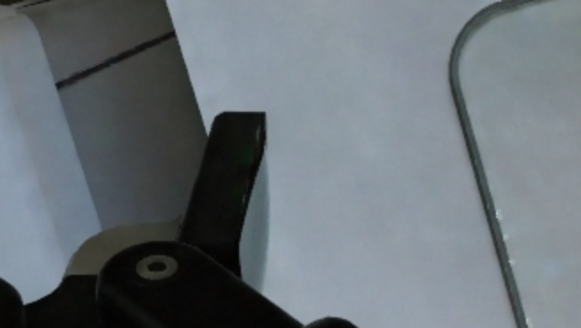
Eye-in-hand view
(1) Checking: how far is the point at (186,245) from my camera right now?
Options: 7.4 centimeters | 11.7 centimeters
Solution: 11.7 centimeters
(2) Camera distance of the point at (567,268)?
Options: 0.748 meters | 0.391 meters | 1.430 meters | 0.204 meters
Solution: 0.391 meters
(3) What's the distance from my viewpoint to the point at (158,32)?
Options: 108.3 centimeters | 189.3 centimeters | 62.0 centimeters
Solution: 62.0 centimeters
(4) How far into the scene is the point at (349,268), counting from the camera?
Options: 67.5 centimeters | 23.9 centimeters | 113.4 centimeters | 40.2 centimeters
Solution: 40.2 centimeters
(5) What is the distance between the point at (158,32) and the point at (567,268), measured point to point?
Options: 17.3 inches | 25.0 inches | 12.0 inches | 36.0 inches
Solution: 12.0 inches
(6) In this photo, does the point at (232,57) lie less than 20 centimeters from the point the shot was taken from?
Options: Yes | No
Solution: No
